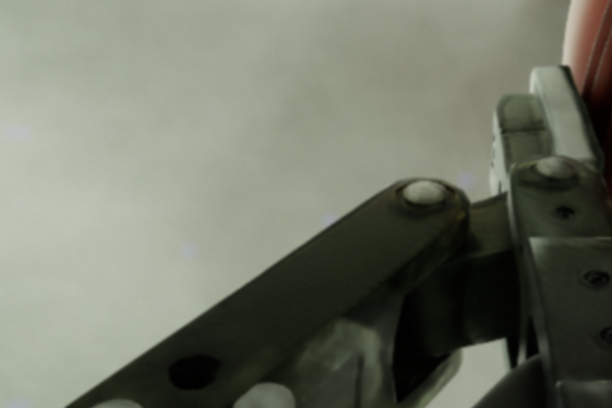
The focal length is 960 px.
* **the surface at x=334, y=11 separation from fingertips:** 7.1 centimeters
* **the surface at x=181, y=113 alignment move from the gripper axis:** left 8.2 centimeters, then down 1.7 centimeters
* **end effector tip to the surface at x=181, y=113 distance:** 9.2 centimeters
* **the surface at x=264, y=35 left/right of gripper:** left
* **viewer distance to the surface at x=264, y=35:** 21.3 centimeters
